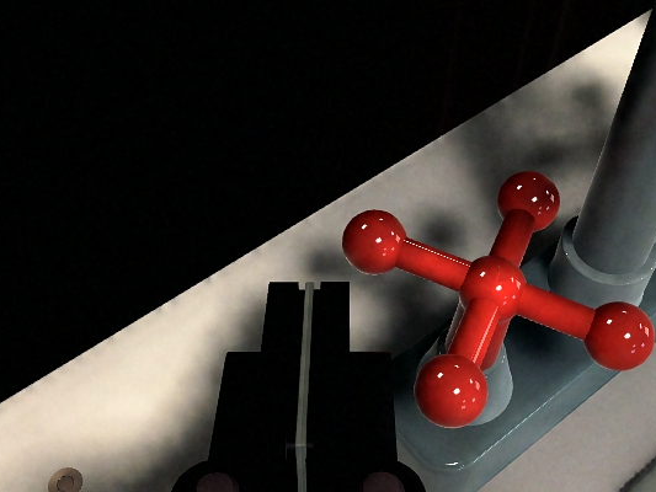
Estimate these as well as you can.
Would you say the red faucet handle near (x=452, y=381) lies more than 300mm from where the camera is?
no
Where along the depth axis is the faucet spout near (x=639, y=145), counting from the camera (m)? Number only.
0.160
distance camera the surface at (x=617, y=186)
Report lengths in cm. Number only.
17.1
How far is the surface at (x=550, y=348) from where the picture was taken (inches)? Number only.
7.8
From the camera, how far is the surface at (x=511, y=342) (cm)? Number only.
19.8
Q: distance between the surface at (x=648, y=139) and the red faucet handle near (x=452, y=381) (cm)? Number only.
5.9
